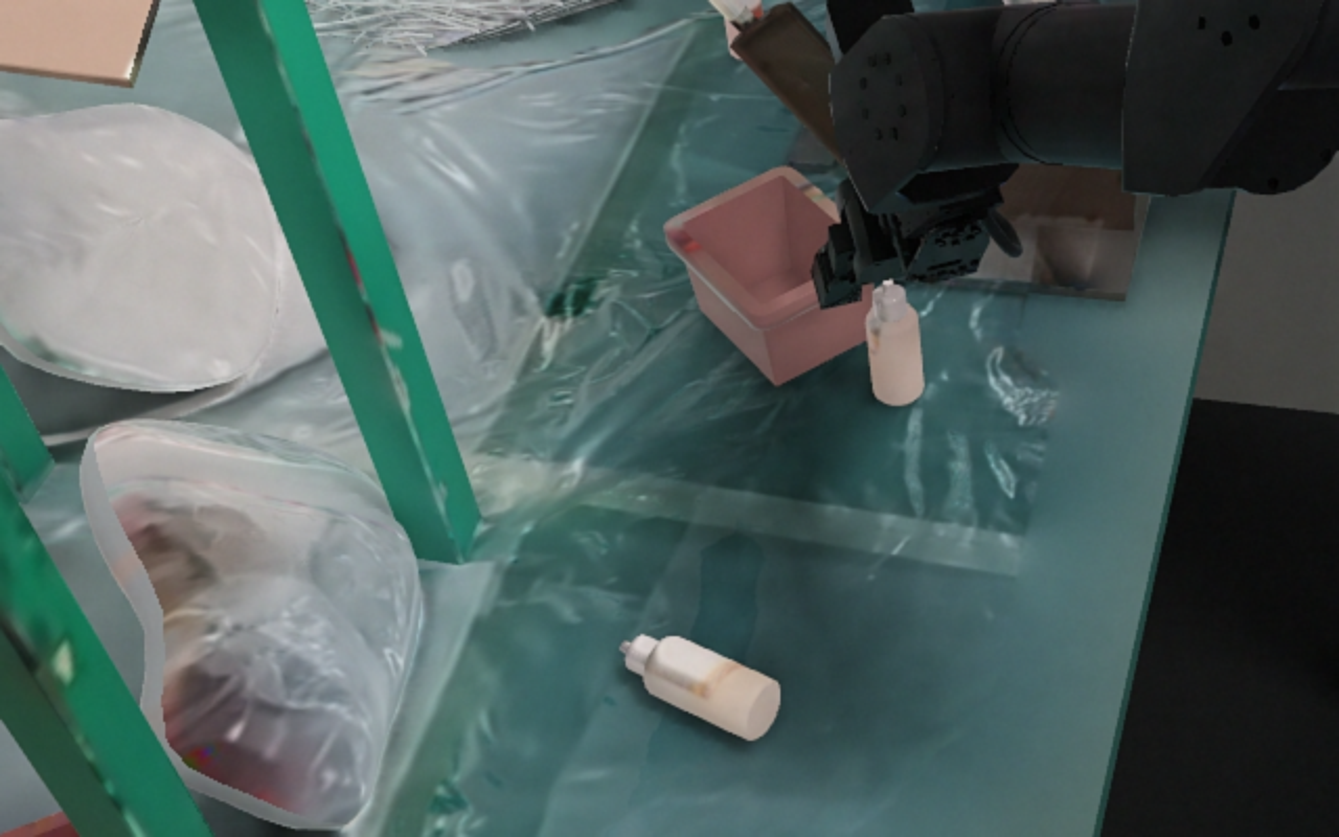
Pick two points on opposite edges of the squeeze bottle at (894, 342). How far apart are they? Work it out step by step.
True span ≈ 3.5 cm
Opposite edges: (868, 345), (920, 340)
Span in pixels = √((920 − 868)² + (345 − 340)²) = 52 px
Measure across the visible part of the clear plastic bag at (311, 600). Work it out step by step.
True span ≈ 18.0 cm
Opposite edges: (144, 647), (418, 571)
Span in pixels = √((418 − 144)² + (647 − 571)²) = 284 px
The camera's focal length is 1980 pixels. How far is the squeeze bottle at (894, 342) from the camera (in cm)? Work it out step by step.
Depth = focal length × true span / span in pixels = 1980 × 3.5 / 52 = 133.3 cm
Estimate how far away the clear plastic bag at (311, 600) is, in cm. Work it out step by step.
Depth = focal length × true span / span in pixels = 1980 × 18.0 / 284 = 125.5 cm
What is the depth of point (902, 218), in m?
1.06
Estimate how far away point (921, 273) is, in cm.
111.5
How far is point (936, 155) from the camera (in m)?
0.94
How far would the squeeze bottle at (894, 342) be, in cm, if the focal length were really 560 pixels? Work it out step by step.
Depth = focal length × true span / span in pixels = 560 × 3.5 / 52 = 37.7 cm
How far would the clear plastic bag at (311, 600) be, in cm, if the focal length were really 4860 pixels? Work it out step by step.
Depth = focal length × true span / span in pixels = 4860 × 18.0 / 284 = 308.0 cm
